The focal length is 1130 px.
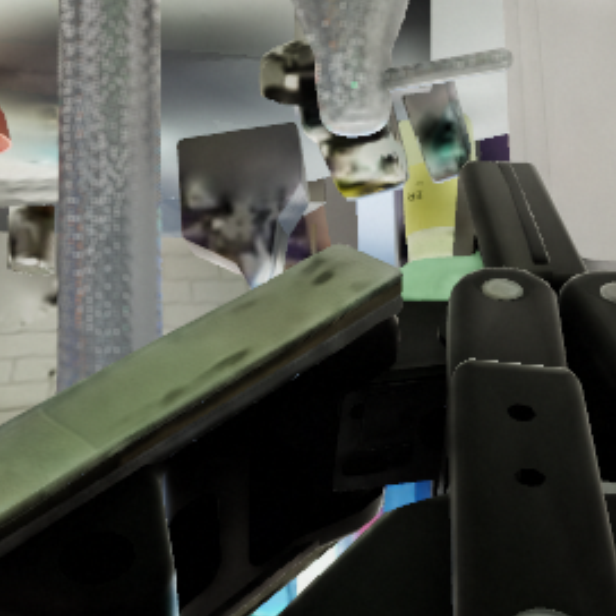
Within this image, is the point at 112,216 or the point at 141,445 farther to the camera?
the point at 112,216

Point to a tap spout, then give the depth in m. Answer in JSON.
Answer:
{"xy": [93, 207], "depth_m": 0.206}

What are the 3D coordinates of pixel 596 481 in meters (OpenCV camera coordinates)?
(0.023, 0.014, 0.090)

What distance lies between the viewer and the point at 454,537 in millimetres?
87

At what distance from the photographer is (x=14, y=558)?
8.6 centimetres

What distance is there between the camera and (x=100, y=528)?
0.292ft

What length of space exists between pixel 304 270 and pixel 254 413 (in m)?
0.020

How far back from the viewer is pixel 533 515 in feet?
0.282

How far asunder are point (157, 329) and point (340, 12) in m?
0.073

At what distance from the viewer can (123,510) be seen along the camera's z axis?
91mm

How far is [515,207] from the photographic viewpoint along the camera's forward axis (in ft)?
0.493

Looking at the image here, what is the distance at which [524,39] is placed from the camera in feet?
1.040

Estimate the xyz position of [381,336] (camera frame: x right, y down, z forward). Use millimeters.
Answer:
(8, 3, 118)

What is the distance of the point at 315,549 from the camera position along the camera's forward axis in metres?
0.125

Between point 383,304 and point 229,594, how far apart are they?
3.4cm

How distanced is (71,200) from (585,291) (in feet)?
0.367
